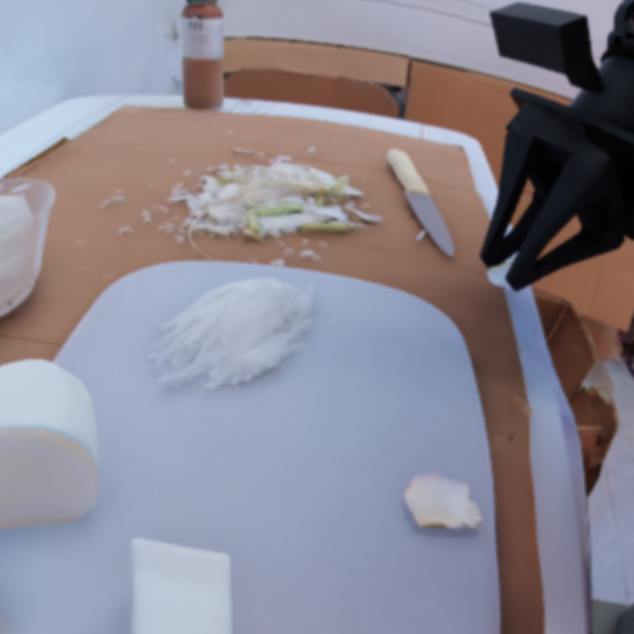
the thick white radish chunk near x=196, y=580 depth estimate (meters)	0.115
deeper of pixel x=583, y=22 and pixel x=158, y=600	pixel x=583, y=22
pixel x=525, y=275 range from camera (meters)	0.288
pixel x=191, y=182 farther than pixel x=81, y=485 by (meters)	0.284
